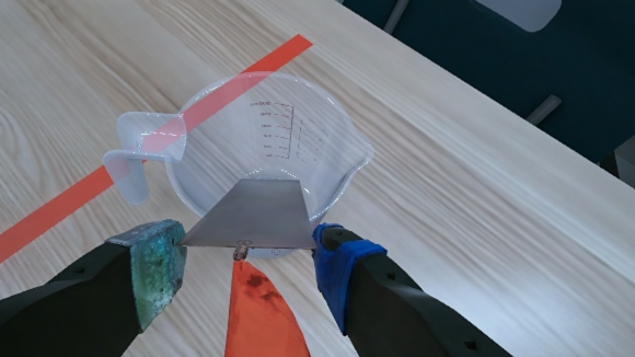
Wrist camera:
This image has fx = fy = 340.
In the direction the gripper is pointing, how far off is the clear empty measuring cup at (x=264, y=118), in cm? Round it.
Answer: 11
